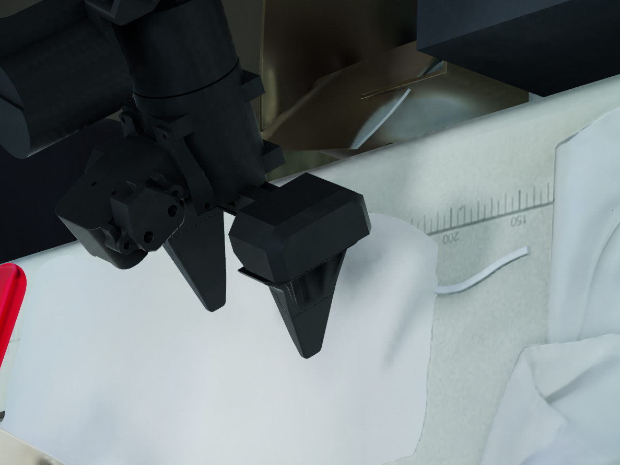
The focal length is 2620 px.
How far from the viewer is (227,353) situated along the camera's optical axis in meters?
1.51

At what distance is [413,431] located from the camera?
1385 mm

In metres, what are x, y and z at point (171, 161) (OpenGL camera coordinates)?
(-0.070, 0.036, -1.317)

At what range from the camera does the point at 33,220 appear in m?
2.50

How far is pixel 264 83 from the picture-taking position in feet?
7.70

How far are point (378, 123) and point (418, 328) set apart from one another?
84.4 cm

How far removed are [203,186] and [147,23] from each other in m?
0.09

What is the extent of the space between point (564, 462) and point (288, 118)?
1.05 m

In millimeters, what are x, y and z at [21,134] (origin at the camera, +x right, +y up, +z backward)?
(-140, 47, -1271)

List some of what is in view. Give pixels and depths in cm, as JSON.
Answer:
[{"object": "red sewing machine attachment", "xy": [8, 278], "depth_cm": 131.2}, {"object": "white strip", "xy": [453, 288], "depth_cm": 138.4}]

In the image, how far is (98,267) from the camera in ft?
5.32

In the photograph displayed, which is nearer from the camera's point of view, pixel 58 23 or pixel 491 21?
pixel 58 23

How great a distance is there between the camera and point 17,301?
1310mm

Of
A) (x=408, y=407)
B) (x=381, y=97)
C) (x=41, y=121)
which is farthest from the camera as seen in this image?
(x=381, y=97)

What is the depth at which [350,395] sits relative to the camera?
1.43m

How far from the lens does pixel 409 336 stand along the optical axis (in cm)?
140.2

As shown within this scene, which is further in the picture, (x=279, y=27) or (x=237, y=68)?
(x=279, y=27)

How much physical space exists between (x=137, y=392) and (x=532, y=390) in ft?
1.09
